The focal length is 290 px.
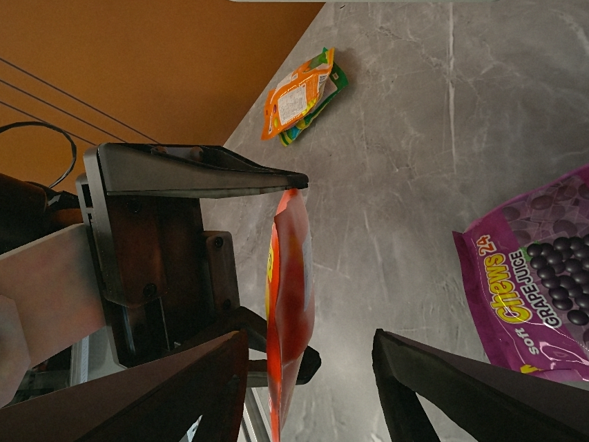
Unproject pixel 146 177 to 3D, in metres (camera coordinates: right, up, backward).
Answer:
(-0.058, 0.017, -0.113)

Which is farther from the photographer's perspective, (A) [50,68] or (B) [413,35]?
(A) [50,68]

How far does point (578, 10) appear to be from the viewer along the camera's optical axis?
294 millimetres

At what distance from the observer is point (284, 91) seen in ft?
1.614

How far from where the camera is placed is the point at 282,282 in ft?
0.243

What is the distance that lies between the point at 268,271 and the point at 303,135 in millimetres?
455

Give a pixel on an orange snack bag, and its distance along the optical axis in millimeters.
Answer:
(293, 101), 477 millimeters

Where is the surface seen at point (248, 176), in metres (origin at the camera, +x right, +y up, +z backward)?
(-0.017, 0.016, -0.105)

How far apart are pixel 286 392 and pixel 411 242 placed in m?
0.274

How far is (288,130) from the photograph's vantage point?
0.518m

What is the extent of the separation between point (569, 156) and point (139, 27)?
0.686m

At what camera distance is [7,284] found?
0.102 metres

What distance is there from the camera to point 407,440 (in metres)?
0.071

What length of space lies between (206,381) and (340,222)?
1.165ft

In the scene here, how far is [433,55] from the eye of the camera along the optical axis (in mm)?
392

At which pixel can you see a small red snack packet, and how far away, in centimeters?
[286,302], 7.9 centimeters

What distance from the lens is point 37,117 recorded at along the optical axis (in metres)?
0.567

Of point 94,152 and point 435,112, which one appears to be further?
point 435,112
